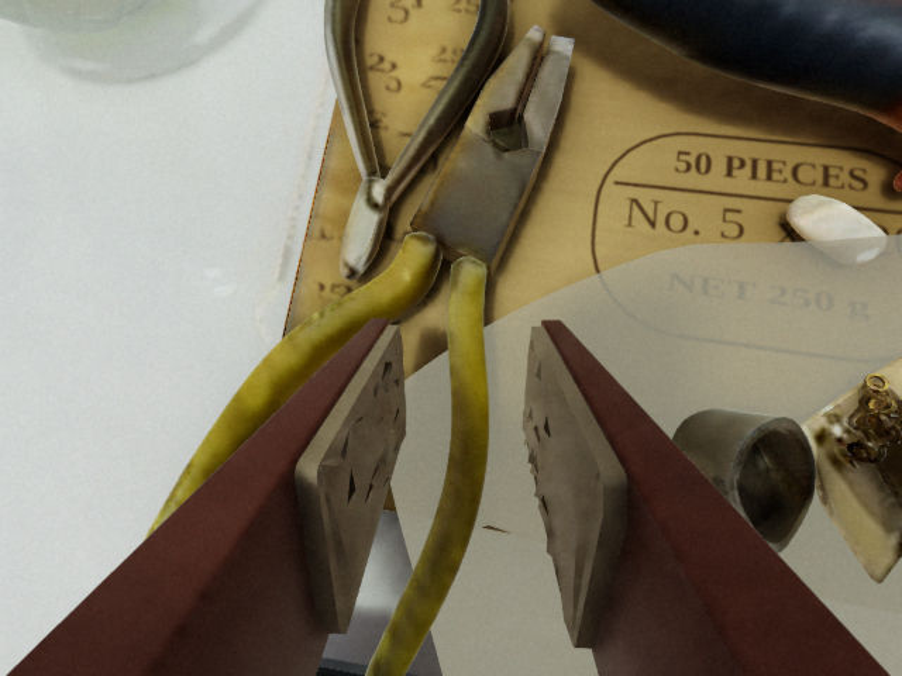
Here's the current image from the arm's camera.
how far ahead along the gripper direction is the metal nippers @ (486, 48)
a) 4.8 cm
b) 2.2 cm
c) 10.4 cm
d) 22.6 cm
a) 4.8 cm
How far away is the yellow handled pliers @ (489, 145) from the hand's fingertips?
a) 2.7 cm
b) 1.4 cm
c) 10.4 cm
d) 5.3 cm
d) 5.3 cm
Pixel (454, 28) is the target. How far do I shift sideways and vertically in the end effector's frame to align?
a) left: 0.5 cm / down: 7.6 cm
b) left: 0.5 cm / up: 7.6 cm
b) left: 0.5 cm / up: 7.6 cm
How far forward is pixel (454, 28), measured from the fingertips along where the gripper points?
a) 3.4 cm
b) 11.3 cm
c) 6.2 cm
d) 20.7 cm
c) 6.2 cm
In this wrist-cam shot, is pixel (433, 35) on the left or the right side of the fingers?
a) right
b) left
b) left
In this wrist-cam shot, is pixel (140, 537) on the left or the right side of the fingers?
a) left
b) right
a) left
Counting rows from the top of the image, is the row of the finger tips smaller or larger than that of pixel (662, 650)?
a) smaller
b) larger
a) smaller
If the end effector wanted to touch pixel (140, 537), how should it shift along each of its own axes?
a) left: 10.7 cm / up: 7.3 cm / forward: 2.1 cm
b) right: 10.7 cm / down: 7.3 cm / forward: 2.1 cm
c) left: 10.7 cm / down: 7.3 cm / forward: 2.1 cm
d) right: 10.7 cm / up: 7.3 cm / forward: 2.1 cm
c) left: 10.7 cm / down: 7.3 cm / forward: 2.1 cm
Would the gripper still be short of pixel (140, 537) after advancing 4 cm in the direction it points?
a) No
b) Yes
a) No
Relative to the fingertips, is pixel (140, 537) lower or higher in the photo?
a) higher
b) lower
b) lower
